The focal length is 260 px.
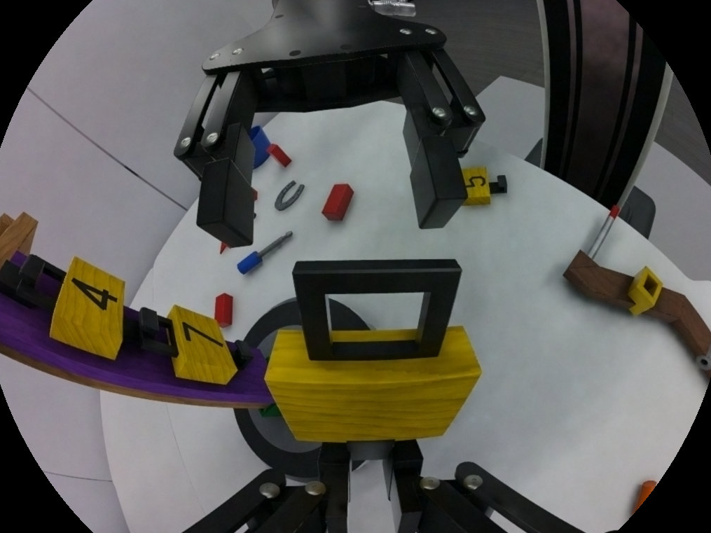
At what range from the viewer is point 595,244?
13.1cm

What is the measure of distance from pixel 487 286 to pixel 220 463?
0.34m

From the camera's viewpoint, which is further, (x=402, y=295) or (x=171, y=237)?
(x=171, y=237)

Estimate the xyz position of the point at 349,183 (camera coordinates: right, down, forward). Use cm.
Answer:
(-0.7, -9.9, 29.5)

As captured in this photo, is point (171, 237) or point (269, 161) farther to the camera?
point (171, 237)

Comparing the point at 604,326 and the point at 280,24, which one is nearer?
the point at 280,24

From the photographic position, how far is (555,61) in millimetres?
229

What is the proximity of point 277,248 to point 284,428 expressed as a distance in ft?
0.67

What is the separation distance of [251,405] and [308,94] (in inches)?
6.82

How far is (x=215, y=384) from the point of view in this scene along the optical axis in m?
0.10

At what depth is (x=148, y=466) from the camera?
26.9cm

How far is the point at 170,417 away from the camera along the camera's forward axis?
11.12 inches

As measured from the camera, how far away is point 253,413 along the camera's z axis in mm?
183

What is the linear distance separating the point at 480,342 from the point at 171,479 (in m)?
0.49

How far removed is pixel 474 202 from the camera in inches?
8.10

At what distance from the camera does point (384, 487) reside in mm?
145

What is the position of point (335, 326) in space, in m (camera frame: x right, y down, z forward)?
(-0.014, 0.044, 0.184)
